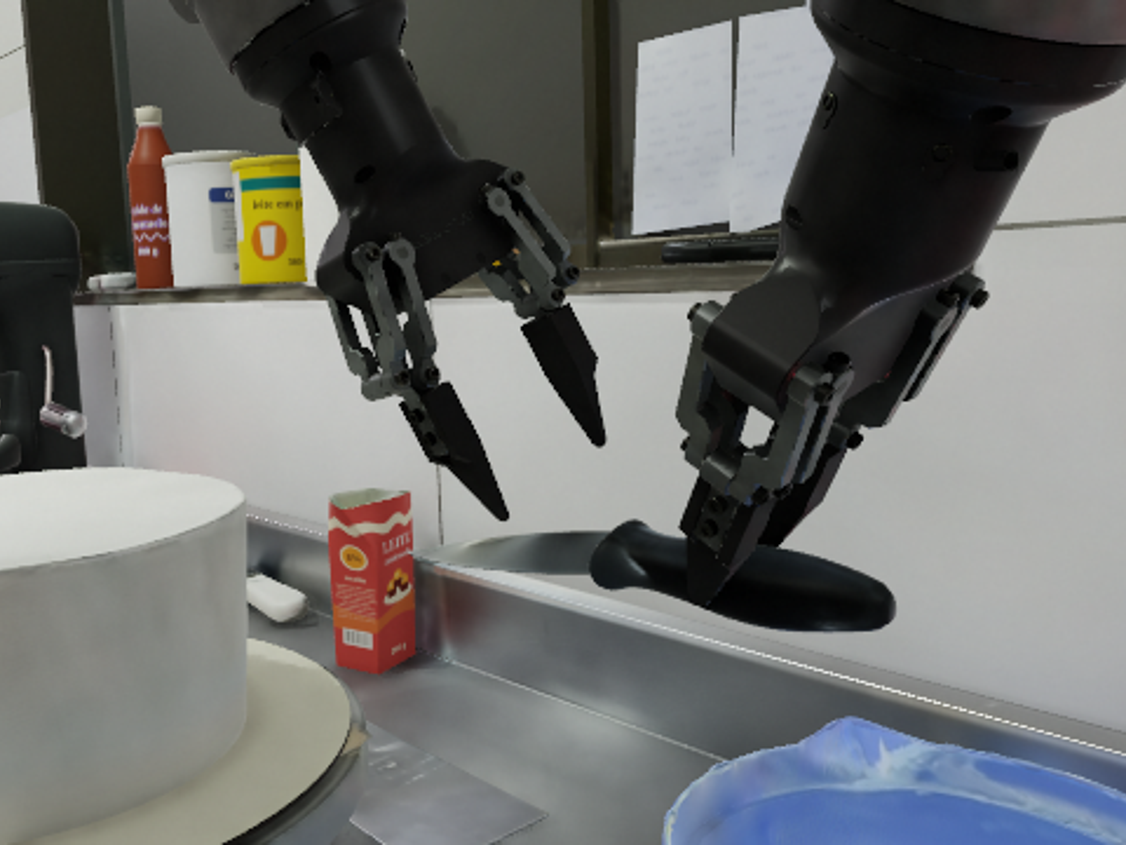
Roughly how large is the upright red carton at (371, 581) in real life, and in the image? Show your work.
True size: about 15.1 cm
Endpoints: (369, 488), (374, 673)
Size in pixels = sqrt((374 - 369)^2 + (673 - 488)^2) = 185 px
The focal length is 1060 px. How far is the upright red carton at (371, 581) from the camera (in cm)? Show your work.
Distance from the camera = focal length * true size / size in pixels = 1060 * 15.1 / 185 = 86.5 cm
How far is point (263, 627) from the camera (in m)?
0.968
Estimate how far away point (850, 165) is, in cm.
24.6
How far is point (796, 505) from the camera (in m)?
0.342
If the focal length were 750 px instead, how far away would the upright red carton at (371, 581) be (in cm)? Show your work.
Distance from the camera = focal length * true size / size in pixels = 750 * 15.1 / 185 = 61.2 cm
